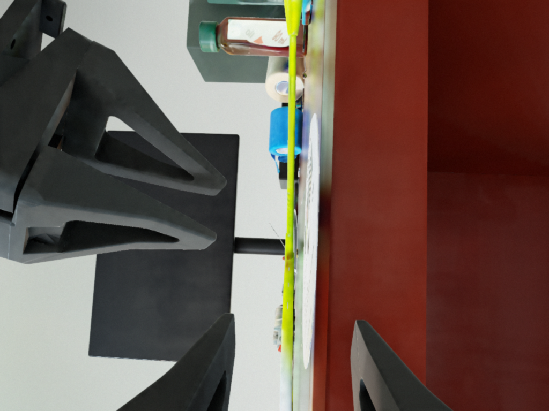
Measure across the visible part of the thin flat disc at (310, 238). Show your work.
Physical span ≈ 10.7 cm
Opposite edges: (306, 369), (315, 113)
Span in the image = sqrt((315 - 306)^2 + (369 - 113)^2) = 256 px
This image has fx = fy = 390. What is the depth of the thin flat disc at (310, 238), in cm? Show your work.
Distance from the camera = focal length * physical span / span in the image = 390 * 10.7 / 256 = 16.3 cm
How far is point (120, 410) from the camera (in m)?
0.062
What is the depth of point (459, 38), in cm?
33.5
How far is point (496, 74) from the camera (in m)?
0.400
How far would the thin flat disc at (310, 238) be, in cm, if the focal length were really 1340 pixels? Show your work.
Distance from the camera = focal length * physical span / span in the image = 1340 * 10.7 / 256 = 56.0 cm
